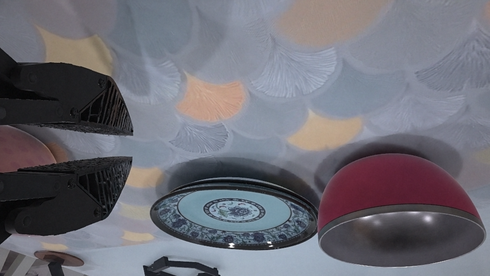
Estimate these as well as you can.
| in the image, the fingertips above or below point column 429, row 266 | above |
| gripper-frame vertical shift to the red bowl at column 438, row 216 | 6 cm down |
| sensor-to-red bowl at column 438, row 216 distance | 28 cm |
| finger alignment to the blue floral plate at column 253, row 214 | 7 cm right, then 8 cm down |
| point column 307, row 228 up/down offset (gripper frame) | 9 cm down |
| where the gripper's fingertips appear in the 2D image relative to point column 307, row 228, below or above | above |
